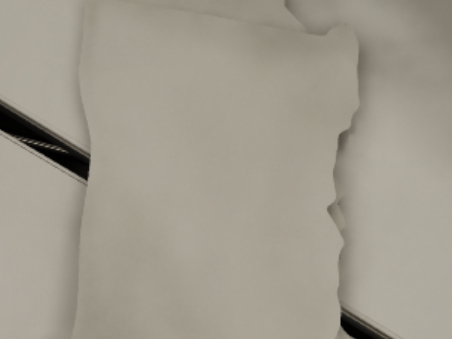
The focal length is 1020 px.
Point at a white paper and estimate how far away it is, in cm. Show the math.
Position in the image: (249, 315)
Edge pixels: (86, 196), (343, 216)
Span in the image = √((343 − 86)² + (216 − 196)²) = 258 px
True span ≈ 12.6 cm
Depth = focal length × true span / span in the image = 1020 × 12.6 / 258 = 49.8 cm
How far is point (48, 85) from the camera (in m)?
0.526
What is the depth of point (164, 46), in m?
0.526
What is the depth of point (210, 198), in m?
0.505
